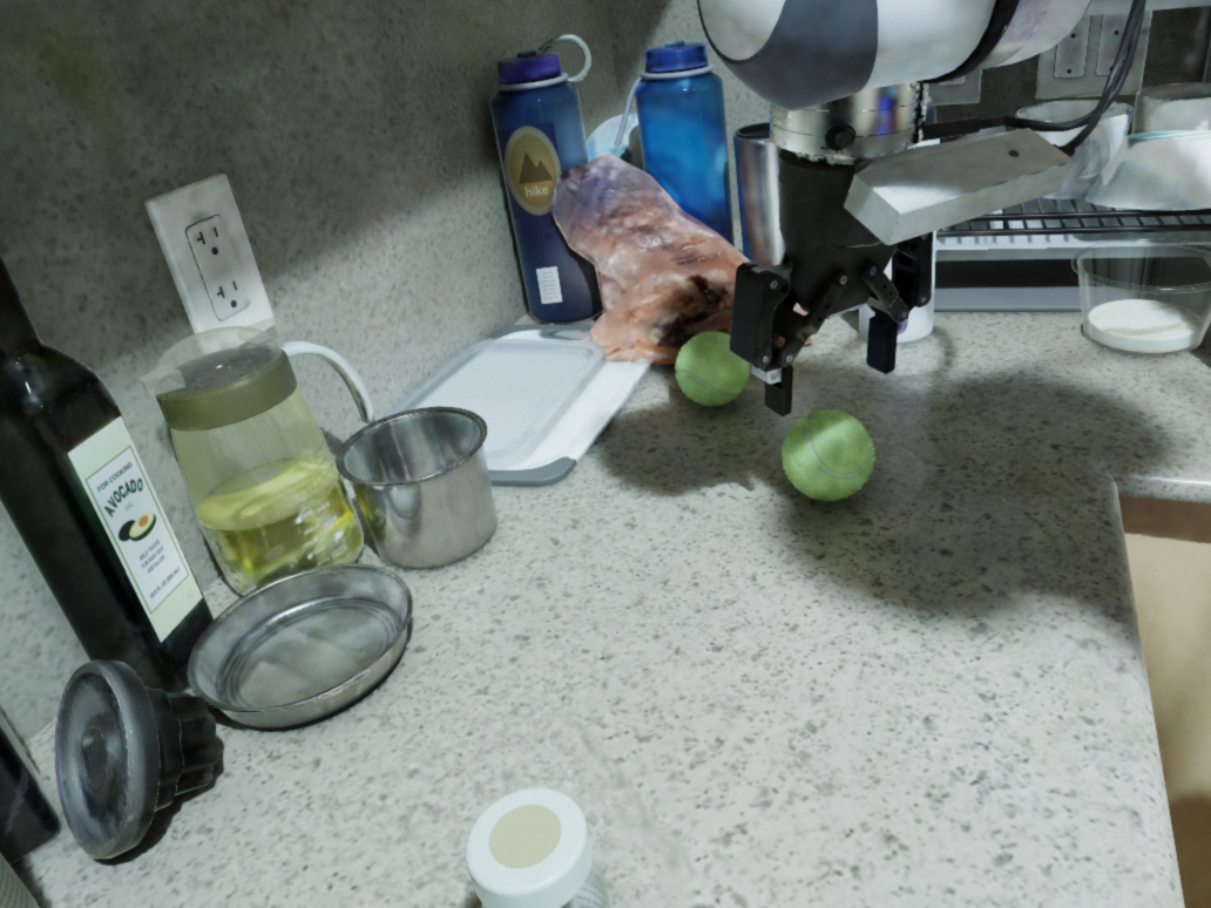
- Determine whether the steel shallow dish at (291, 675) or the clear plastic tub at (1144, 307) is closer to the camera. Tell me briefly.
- Pretty sure it's the steel shallow dish.
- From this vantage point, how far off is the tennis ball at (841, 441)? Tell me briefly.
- 620 millimetres from the camera.
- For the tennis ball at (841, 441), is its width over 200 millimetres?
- no
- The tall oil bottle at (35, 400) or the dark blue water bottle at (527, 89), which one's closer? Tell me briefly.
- The tall oil bottle sits closer.
